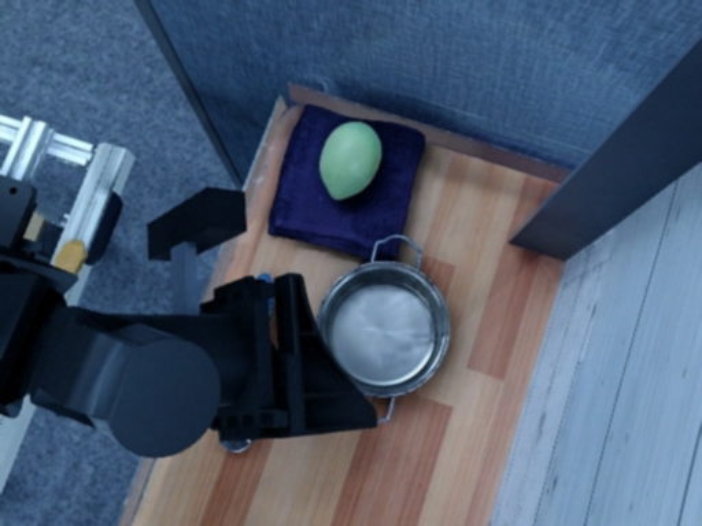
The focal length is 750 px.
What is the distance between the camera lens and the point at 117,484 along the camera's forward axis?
1.14 meters

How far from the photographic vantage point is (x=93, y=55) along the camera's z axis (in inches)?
50.13

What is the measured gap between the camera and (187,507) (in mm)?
553

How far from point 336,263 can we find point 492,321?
13.0cm

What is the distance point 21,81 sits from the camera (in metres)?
1.26

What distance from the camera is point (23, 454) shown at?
114.6 cm

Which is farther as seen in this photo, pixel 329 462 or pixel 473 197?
pixel 473 197

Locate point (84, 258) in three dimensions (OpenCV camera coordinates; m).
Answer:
(-0.209, -0.004, 0.583)

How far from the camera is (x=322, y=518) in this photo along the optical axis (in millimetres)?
550

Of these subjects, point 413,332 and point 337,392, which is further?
point 413,332

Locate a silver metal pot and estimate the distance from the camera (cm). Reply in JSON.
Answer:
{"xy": [391, 323], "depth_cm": 57.6}

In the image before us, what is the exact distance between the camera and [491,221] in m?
0.59

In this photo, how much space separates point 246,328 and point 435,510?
0.21 metres

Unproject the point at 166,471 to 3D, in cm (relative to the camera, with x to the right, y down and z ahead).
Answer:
(-13.8, 15.6, 55.8)

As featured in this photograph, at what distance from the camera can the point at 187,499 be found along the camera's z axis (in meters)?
0.55

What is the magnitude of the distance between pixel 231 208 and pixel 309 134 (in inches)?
6.66

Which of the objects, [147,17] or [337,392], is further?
[147,17]

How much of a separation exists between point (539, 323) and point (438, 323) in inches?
3.13
